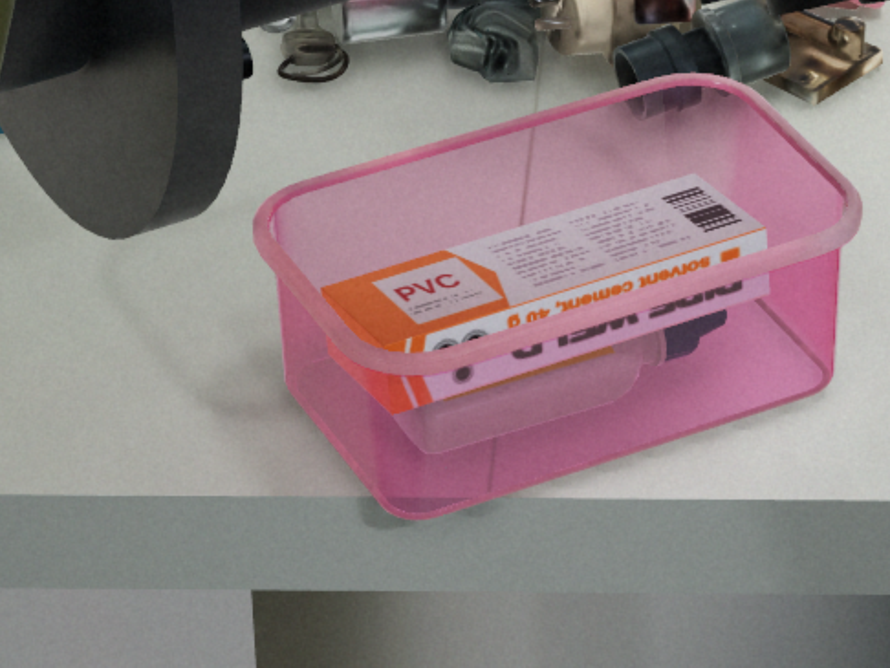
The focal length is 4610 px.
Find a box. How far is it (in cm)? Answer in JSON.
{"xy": [727, 323], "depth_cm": 152.8}
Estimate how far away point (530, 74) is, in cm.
173.6
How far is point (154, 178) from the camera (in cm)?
98.4
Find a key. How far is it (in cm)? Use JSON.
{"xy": [308, 35], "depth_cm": 176.1}
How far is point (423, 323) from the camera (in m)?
1.52
